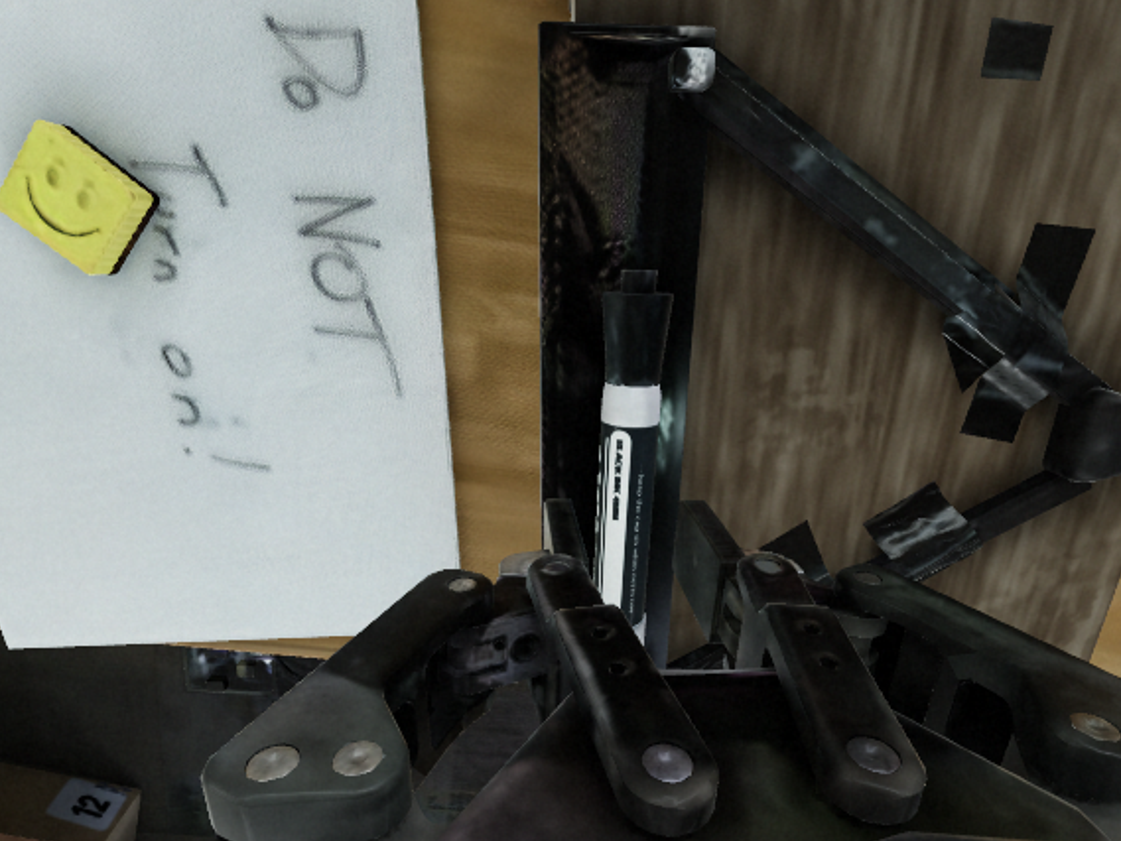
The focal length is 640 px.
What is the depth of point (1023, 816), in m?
0.077
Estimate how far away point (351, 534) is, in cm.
40.9
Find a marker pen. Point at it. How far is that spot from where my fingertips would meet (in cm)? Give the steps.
Where the fingertips would meet: at (623, 534), depth: about 17.6 cm
Marker pen: at (619, 578), depth: about 19.3 cm
Ahead = object depth - fingertip depth = 19.3 - 17.6 = 1.7 cm
Right of the fingertips: about 0.0 cm
Down from the fingertips: about 1.4 cm
Straight-line distance = sqrt(ahead^2 + right^2 + down^2) = sqrt(1.7^2 + 0.0^2 + 1.4^2) = 2.2 cm
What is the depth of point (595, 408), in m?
0.190
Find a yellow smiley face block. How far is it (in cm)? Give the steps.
Position in the image: (91, 203)
Edges: (44, 241), (106, 155)
Size in the image = sqrt((106 - 44)^2 + (241 - 155)^2) = 106 px
Real size: about 5.3 cm
Depth = focal length * real size / size in the image = 640 * 5.3 / 106 = 32.0 cm
